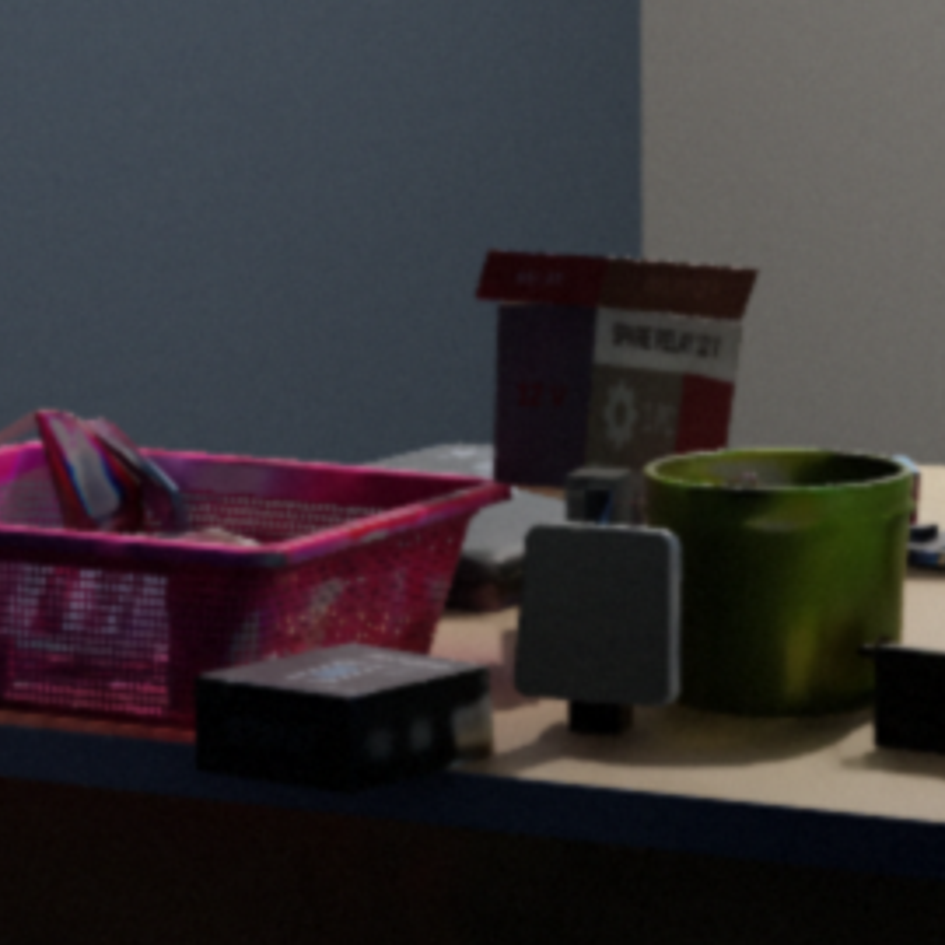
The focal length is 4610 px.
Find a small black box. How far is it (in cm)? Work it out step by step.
Location: (362, 722)
Opposite edges: (196, 725), (493, 713)
Span in the image = sqrt((493 - 196)^2 + (725 - 713)^2) = 297 px
Physical span ≈ 13.0 cm
Distance = focal length * physical span / span in the image = 4610 * 13.0 / 297 = 201.8 cm
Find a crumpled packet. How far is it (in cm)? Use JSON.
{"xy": [120, 498], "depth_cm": 228.4}
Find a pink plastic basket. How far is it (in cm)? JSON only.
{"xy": [313, 558], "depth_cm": 208.3}
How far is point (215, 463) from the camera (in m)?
2.303
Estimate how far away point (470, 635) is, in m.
2.316
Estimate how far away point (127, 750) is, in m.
2.079
